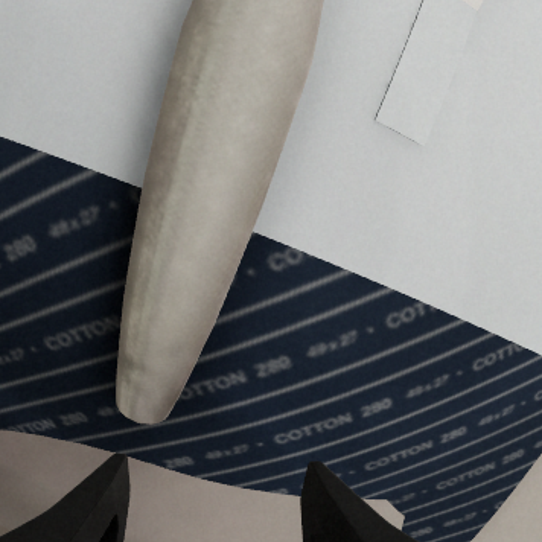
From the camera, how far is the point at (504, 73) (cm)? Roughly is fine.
The camera is 12 centimeters from the point at (504, 73).

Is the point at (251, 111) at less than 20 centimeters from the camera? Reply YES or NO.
YES.

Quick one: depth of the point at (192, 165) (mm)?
That's 90 millimeters.

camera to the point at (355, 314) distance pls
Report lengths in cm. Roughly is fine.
14 centimeters from the camera.

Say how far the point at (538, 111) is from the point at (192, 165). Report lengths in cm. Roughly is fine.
They're about 11 centimeters apart.

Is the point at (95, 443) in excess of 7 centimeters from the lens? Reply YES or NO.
YES.

